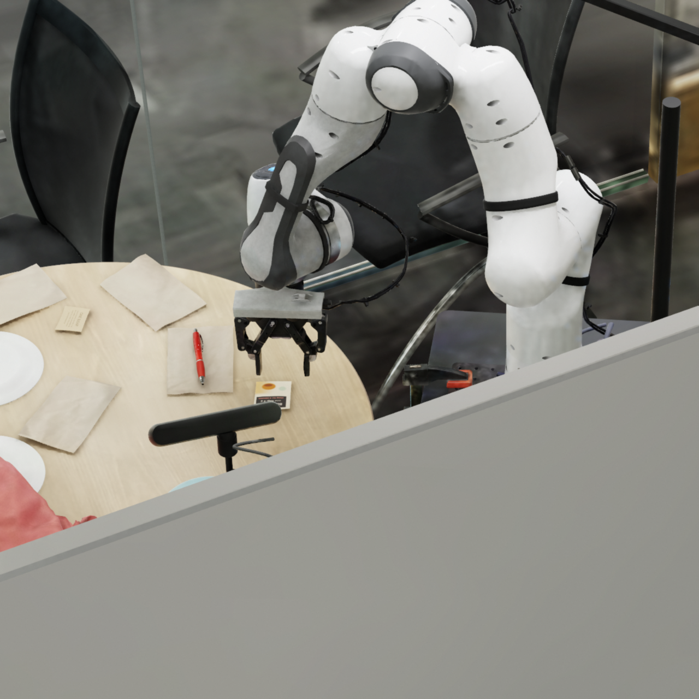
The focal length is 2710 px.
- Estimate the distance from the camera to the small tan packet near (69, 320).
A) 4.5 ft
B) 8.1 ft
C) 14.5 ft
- C
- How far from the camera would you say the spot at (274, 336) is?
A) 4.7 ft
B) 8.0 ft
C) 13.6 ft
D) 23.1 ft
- C
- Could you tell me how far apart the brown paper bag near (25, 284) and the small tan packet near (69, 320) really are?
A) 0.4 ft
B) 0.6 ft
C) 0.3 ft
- A
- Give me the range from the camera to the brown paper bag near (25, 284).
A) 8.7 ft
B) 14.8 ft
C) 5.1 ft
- B
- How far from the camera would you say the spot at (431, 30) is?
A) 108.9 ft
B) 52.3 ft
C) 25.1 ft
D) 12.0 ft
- D
